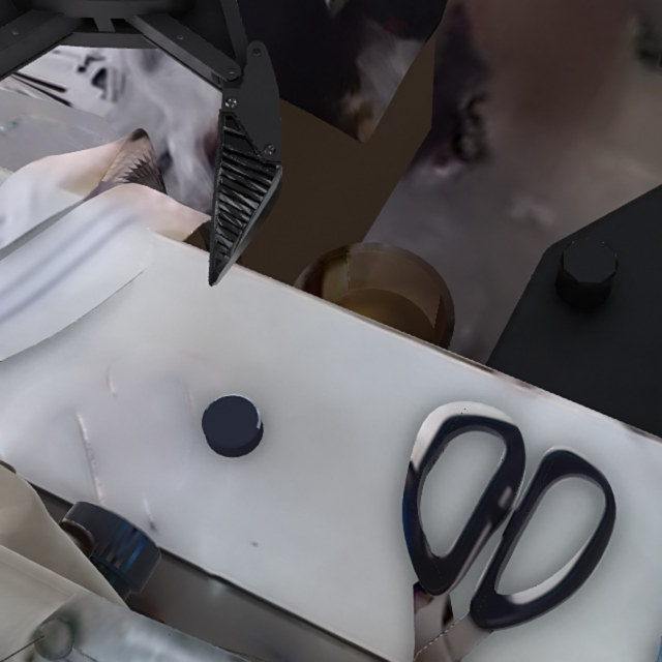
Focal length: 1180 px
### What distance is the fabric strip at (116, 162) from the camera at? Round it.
64cm

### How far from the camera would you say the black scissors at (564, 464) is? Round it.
49cm

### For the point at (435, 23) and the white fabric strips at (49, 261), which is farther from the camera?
the point at (435, 23)

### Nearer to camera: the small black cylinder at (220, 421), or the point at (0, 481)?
the point at (0, 481)

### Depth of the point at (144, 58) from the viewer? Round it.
86cm

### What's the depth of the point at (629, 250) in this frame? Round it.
115cm

